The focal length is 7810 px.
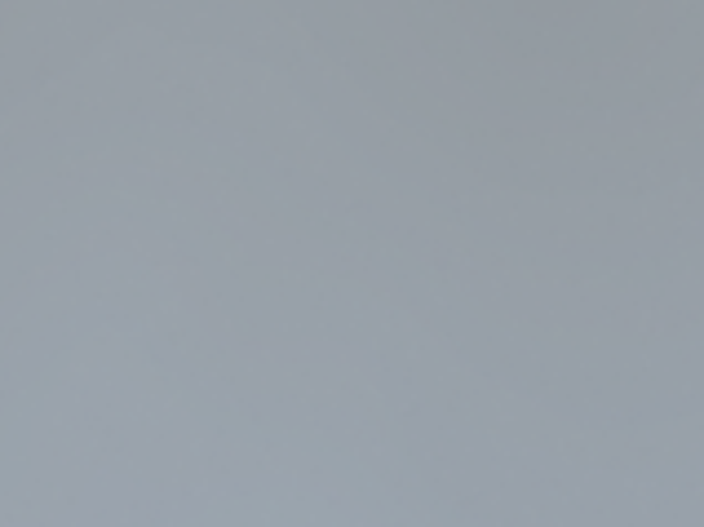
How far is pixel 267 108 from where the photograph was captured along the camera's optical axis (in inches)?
171.59

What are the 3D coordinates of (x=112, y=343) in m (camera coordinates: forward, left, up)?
(4.459, 0.136, -0.045)

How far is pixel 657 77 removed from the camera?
427.4 cm

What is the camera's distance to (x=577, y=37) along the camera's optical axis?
14.036 ft

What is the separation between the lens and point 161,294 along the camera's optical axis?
4434 mm

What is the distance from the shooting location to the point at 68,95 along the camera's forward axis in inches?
173.00

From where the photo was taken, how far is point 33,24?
4381 mm

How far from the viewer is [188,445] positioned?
4474 millimetres

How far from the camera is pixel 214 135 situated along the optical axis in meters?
4.377

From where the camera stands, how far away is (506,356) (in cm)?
438.2
